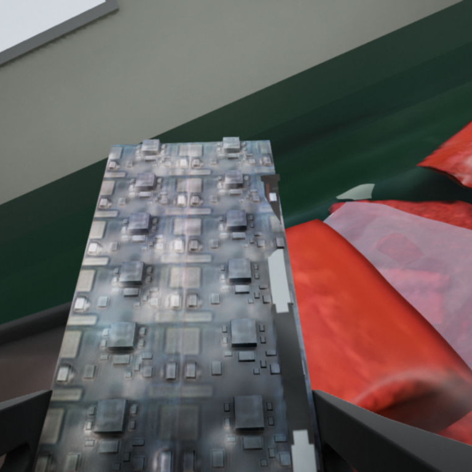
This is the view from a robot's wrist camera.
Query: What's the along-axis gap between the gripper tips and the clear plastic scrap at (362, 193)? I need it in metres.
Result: 0.239m
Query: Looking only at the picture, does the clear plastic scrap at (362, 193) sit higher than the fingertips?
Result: Yes
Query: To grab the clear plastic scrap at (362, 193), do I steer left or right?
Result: Right
